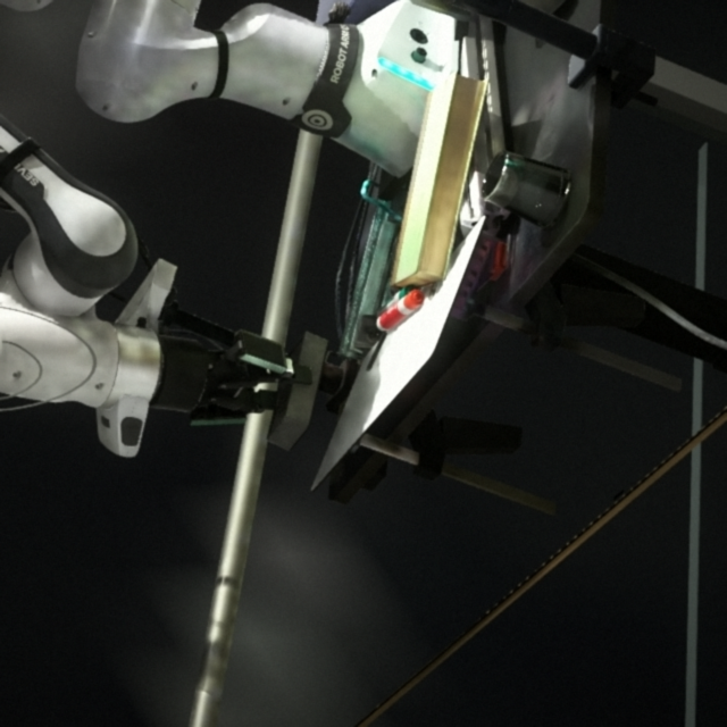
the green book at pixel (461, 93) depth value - 275 cm
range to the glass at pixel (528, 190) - 261 cm
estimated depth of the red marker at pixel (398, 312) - 282 cm
